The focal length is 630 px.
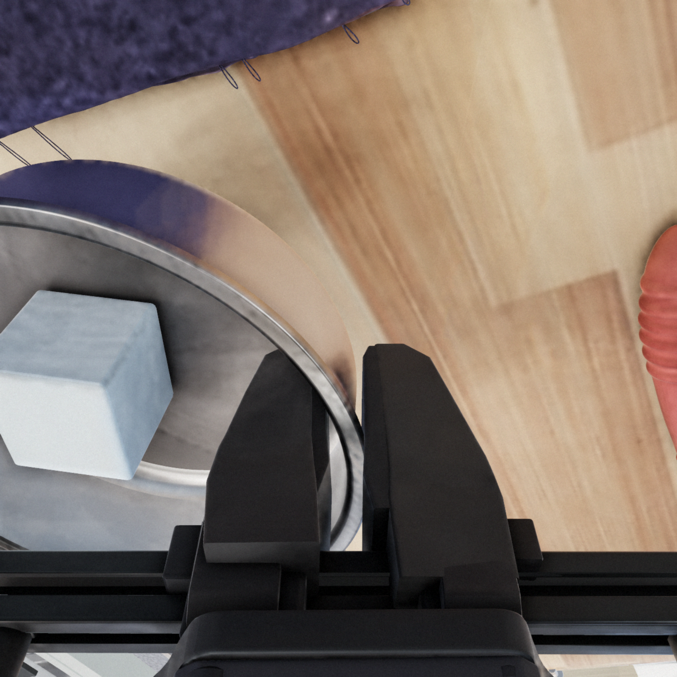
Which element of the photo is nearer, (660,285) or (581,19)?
(581,19)

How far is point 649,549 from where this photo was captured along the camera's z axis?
0.216m

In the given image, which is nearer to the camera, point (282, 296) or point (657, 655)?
point (282, 296)

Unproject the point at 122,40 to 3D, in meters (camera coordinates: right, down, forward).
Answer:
(-0.039, -0.054, 0.113)

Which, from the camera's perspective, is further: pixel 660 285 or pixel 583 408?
pixel 583 408

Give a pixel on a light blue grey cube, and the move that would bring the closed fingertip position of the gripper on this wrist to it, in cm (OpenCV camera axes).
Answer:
[63, 418], offset (-4.8, 0.4, -1.4)

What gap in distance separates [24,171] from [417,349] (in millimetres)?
106

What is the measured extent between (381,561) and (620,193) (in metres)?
0.098

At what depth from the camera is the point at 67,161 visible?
0.098 m

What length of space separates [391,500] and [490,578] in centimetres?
1.5

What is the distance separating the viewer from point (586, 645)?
8.3 centimetres

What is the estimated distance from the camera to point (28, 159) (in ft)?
0.490

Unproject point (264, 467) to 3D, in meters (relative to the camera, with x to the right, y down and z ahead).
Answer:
(-0.010, 0.017, 0.084)

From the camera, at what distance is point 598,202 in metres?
0.139

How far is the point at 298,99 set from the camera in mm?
133

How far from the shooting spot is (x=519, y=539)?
85 mm

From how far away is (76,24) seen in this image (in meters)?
0.112
